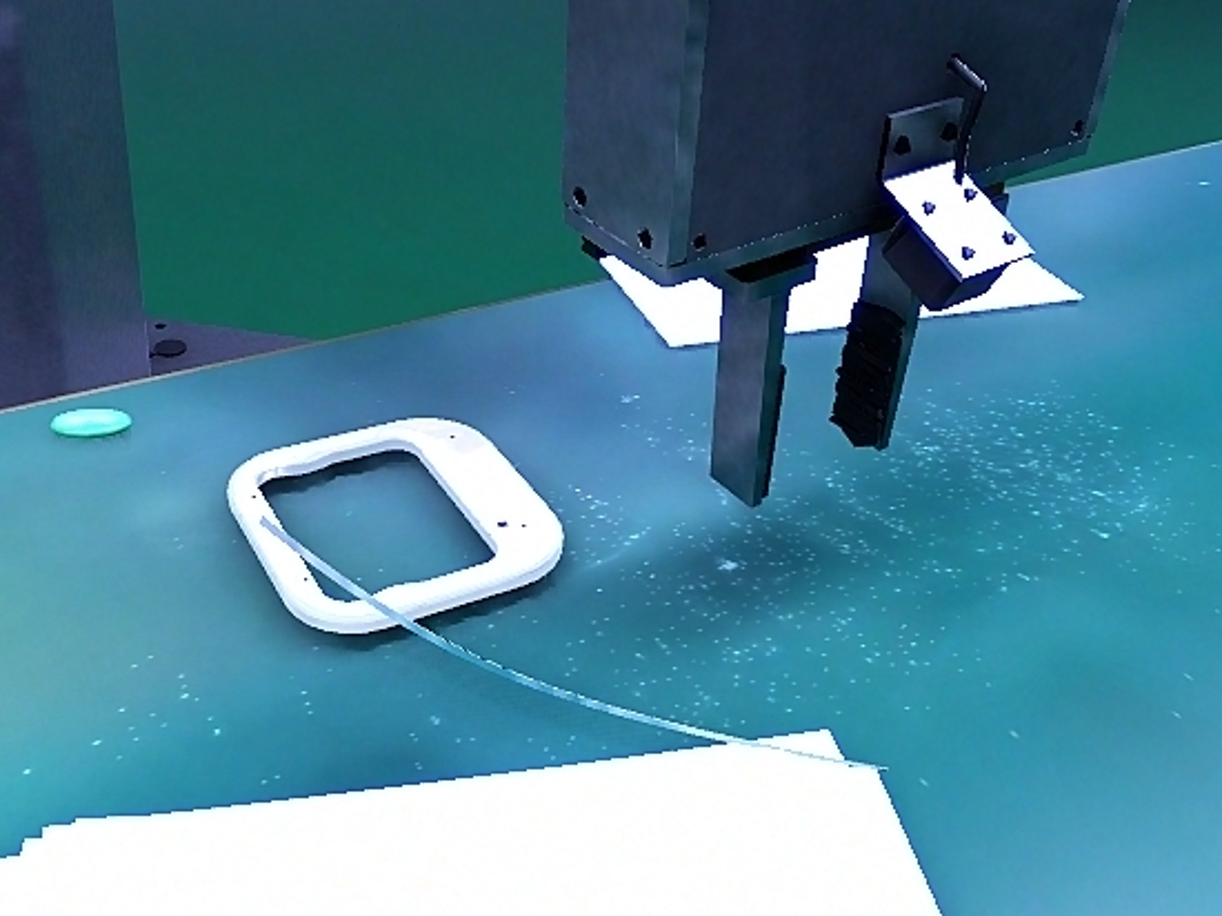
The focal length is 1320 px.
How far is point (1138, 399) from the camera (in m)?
0.544
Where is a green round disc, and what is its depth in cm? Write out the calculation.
Location: (101, 423)
Endpoints: (51, 423), (130, 423)
Size in pixels = 130 − 51 = 79 px
True size ≈ 2.6 cm
Depth = focal length × true size / size in pixels = 1320 × 2.6 / 79 = 43.4 cm
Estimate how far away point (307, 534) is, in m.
0.423
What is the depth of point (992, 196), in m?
0.386
